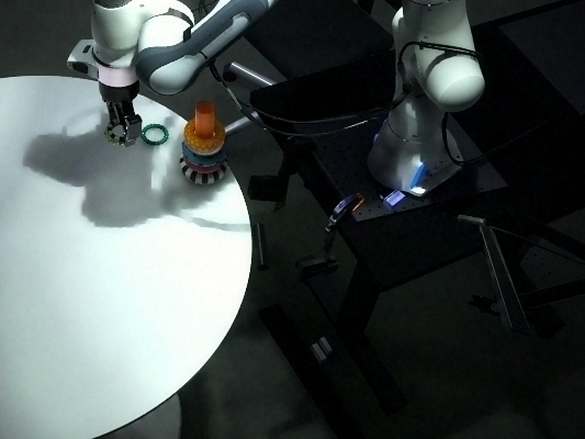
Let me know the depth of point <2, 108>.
1.8 metres
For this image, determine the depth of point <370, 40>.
2.9 metres
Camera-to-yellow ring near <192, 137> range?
1.7 metres
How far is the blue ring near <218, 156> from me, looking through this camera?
1.7 metres
